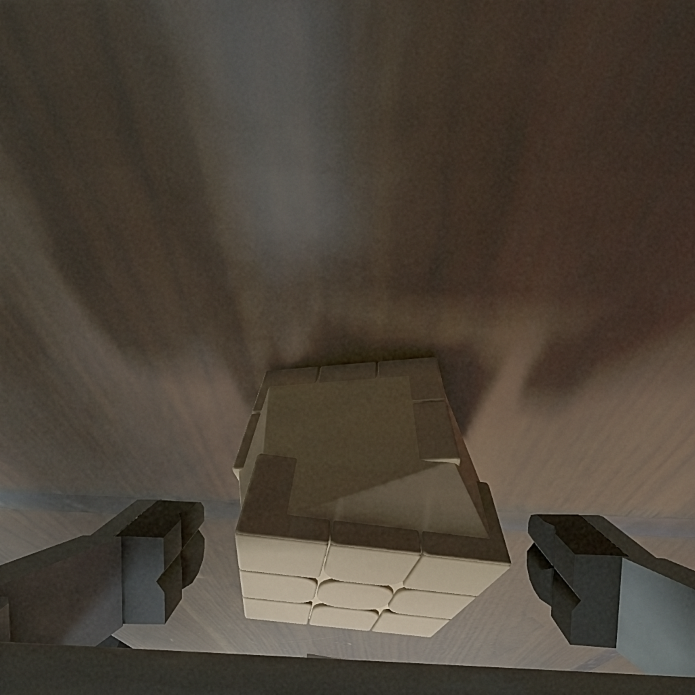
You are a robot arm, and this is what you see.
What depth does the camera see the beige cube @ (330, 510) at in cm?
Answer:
7.1 cm.
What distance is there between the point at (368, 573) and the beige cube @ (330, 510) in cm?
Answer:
1.7 cm.
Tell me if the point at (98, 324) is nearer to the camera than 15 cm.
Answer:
Yes.
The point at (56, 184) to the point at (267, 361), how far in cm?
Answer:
6.7 cm.
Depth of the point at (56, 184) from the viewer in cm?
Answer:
8.1 cm.
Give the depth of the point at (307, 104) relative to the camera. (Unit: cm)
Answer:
6.9 cm.
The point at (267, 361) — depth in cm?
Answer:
11.1 cm.
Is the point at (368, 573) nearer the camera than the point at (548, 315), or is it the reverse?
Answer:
The point at (368, 573).
